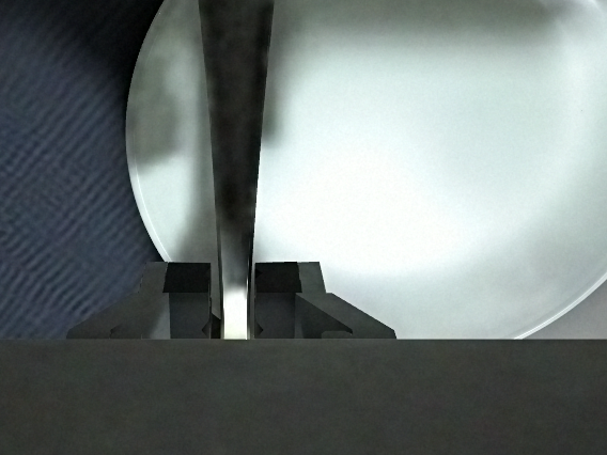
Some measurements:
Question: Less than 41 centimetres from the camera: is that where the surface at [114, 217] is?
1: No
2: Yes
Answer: 2

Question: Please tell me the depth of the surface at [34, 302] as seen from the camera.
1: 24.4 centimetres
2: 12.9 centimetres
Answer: 1

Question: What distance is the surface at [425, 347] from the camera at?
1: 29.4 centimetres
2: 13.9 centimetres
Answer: 2

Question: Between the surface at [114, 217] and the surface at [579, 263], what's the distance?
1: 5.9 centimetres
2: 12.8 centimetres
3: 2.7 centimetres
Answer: 2

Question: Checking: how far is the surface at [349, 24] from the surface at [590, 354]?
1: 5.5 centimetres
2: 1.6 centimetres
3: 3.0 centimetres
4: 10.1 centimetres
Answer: 4

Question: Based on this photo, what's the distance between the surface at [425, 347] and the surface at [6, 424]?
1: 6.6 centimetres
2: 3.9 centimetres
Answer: 1

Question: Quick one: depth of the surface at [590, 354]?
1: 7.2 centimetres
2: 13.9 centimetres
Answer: 2

